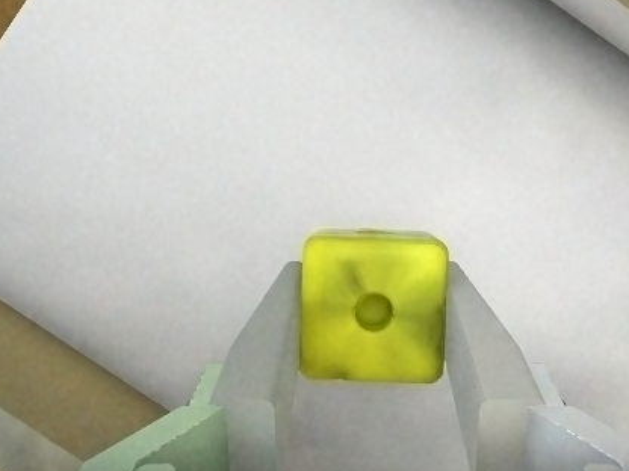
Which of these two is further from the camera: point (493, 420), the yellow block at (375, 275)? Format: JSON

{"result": "yellow block at (375, 275)"}

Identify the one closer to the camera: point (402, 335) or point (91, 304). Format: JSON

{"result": "point (402, 335)"}

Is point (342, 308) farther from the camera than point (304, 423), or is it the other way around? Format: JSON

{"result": "point (304, 423)"}

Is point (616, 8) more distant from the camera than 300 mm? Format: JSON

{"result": false}

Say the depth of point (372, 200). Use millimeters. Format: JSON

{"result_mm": 262}

